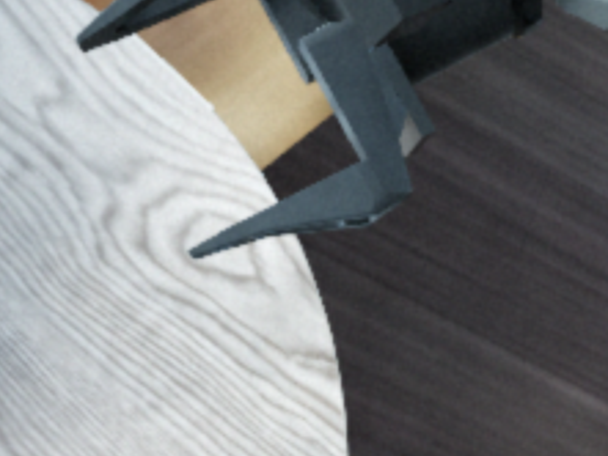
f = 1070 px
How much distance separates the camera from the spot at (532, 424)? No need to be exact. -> about 1.8 m
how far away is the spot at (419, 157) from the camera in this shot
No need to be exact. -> about 1.9 m
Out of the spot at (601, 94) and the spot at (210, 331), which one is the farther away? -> the spot at (601, 94)
